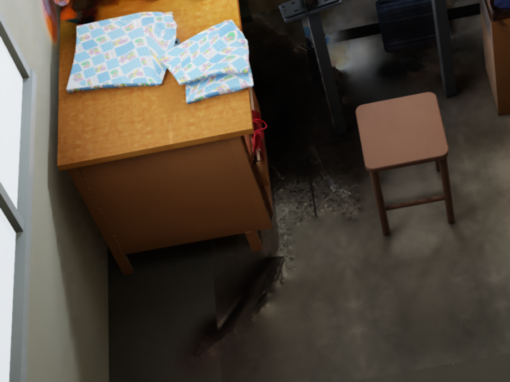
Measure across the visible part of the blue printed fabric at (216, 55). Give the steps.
True span ≈ 27.5 cm
Endpoints: (175, 78), (247, 40)
Apparent span = √((247 − 175)² + (78 − 40)²) = 81 px
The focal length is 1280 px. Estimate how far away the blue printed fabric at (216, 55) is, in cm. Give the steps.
Depth = focal length × true span / apparent span = 1280 × 27.5 / 81 = 434.6 cm
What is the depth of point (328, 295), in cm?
456.2
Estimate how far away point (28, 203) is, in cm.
378.4
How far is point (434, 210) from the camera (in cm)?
470.7
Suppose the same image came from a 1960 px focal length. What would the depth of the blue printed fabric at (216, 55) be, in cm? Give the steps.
Depth = focal length × true span / apparent span = 1960 × 27.5 / 81 = 665.4 cm
